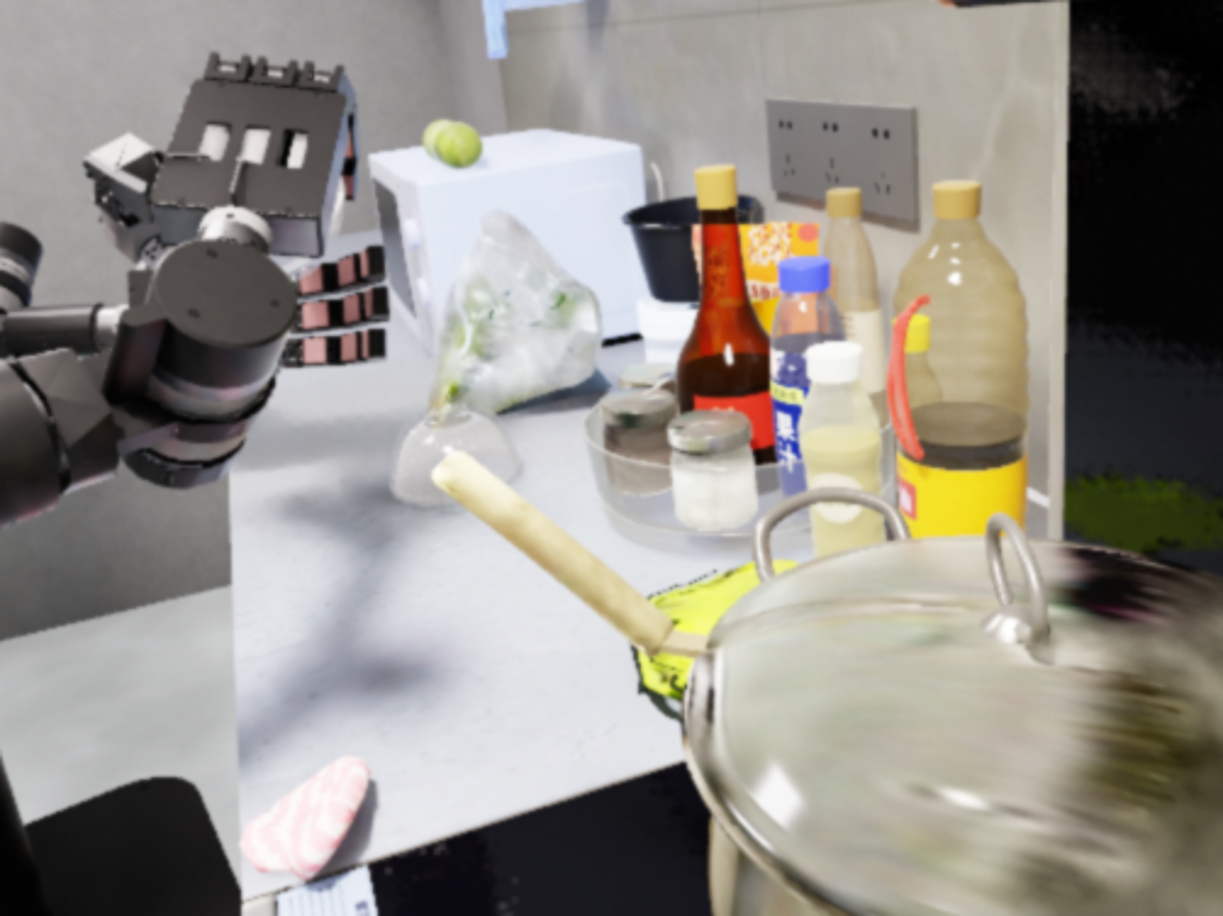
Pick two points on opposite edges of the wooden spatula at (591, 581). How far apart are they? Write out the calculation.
Real size ~ 13.0 cm
Endpoints: (438, 465), (691, 657)
Size in the image = sqrt((691 - 438)**2 + (657 - 465)**2) = 318 px
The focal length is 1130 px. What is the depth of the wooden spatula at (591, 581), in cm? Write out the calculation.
Distance = focal length * real size / size in the image = 1130 * 13.0 / 318 = 46.2 cm
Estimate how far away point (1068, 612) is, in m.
0.409
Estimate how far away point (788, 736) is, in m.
0.379
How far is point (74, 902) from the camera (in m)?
1.172
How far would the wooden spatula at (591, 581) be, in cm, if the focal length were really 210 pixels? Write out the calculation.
Distance = focal length * real size / size in the image = 210 * 13.0 / 318 = 8.6 cm
